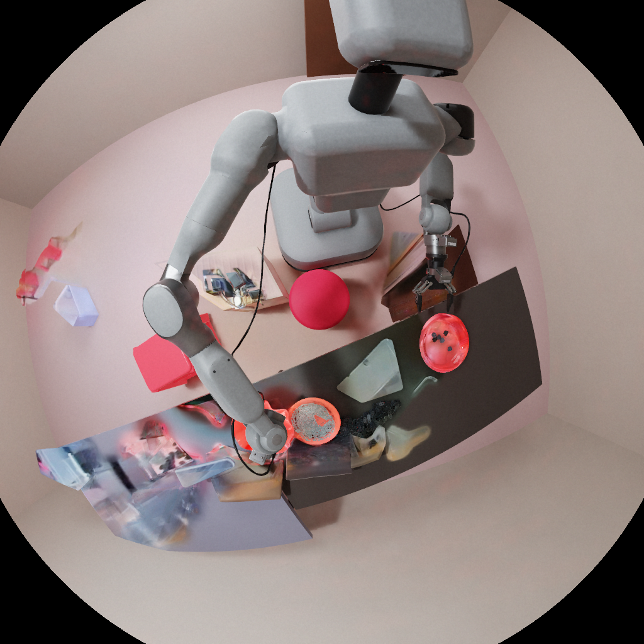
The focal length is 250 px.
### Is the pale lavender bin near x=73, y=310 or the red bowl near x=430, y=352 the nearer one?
the red bowl

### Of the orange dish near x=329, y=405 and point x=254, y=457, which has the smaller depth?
point x=254, y=457

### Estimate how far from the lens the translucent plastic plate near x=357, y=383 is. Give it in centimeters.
about 89.3 cm

